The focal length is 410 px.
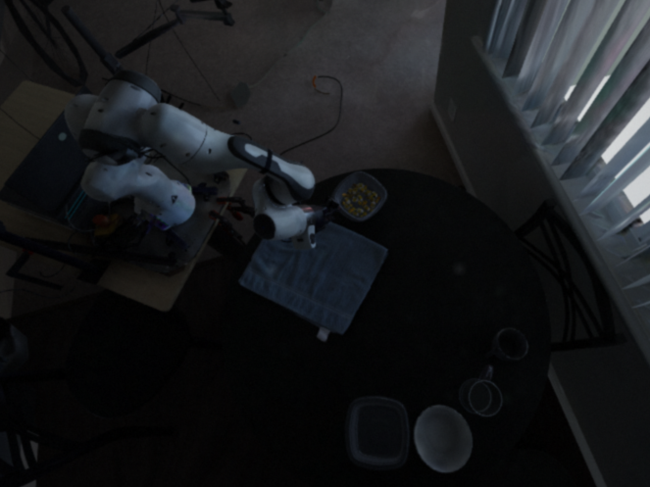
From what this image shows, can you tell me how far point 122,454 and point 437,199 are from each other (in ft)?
6.126

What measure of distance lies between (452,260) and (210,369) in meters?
1.379

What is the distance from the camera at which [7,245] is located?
1634 millimetres

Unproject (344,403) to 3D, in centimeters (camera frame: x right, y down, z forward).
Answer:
(6.7, 48.1, 128.7)

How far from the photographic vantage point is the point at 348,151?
7.958 feet

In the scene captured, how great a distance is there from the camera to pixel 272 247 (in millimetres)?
1479

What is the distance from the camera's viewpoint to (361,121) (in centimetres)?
248.3

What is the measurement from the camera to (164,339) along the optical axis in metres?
1.734

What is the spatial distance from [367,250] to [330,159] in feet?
3.757

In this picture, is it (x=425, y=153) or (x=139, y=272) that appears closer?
(x=139, y=272)

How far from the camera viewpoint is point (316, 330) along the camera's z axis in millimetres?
1369

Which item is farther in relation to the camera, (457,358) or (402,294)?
(402,294)

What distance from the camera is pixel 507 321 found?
1.280 meters

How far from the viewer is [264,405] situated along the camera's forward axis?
132.4cm

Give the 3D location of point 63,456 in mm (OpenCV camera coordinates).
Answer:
(-811, 659, 1432)

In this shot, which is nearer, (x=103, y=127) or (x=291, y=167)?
(x=103, y=127)

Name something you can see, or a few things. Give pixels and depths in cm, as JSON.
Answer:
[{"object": "blue towel", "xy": [327, 299], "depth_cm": 138.8}, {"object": "clear glass mug", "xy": [488, 401], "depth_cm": 120.3}, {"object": "empty clear plastic container", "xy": [378, 446], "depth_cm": 123.4}, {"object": "white bowl", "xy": [434, 428], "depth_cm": 121.5}, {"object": "chair", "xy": [104, 374], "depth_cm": 172.8}]

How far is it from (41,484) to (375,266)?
6.273 ft
